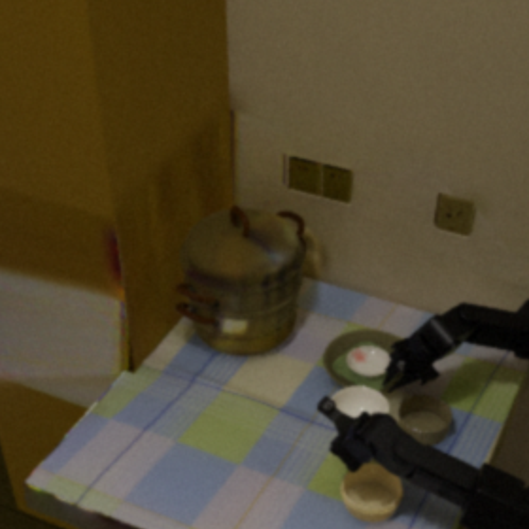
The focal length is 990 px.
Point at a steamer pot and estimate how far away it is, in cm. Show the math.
Position in the image: (274, 329)
Opposite edges: (194, 332), (296, 313)
Size in pixels = √((296 − 194)² + (332 − 313)²) = 104 px
True size ≈ 23.8 cm
Distance from the camera = focal length × true size ÷ size in pixels = 990 × 23.8 ÷ 104 = 226.6 cm
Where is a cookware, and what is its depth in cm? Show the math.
Position in the image: (238, 261)
Opposite edges: (179, 249), (304, 249)
Size in pixels = 304 − 179 = 125 px
True size ≈ 27.7 cm
Distance from the camera = focal length × true size ÷ size in pixels = 990 × 27.7 ÷ 125 = 219.4 cm
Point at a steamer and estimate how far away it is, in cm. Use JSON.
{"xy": [229, 301], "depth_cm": 212.0}
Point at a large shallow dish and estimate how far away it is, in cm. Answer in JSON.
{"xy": [365, 335], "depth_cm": 228.1}
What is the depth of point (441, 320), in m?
1.93
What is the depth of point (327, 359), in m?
2.22
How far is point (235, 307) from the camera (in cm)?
212.9
